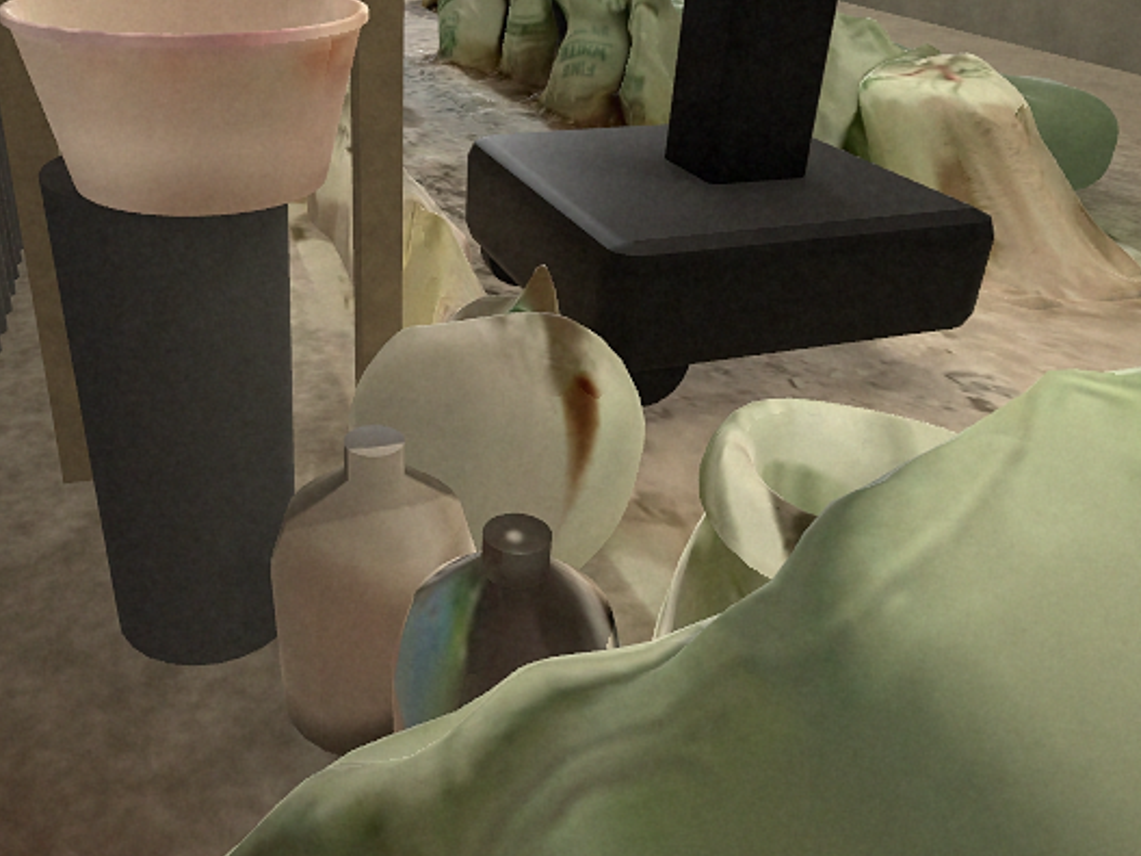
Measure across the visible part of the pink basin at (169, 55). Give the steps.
Real size ≈ 21.5 cm
Edges: (39, 98), (343, 98)
Apparent size = 343 − 39 = 304 px
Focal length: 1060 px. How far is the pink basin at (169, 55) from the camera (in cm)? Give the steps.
Distance from the camera = focal length × real size ÷ apparent size = 1060 × 21.5 ÷ 304 = 75.0 cm
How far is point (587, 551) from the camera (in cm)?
108.3
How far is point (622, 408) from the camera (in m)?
1.018
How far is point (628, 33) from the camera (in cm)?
279.1
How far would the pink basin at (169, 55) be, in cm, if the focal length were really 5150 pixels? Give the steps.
Distance from the camera = focal length × real size ÷ apparent size = 5150 × 21.5 ÷ 304 = 364.2 cm
